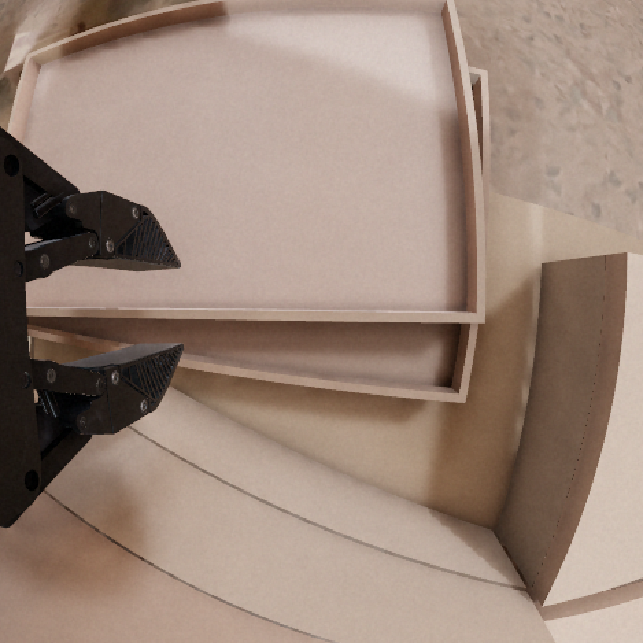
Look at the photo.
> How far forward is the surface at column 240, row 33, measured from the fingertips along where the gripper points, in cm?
4.1 cm
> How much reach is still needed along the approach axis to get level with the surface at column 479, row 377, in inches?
3.4 in
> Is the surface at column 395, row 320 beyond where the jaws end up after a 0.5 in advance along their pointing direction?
yes
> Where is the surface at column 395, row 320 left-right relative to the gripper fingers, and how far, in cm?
12.6 cm right
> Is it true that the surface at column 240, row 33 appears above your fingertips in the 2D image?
yes
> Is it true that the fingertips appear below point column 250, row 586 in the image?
no
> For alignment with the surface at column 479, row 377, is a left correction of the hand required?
no
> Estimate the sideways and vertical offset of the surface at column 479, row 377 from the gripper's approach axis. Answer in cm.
20.2 cm right; 5.6 cm down
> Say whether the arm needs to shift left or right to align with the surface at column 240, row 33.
right
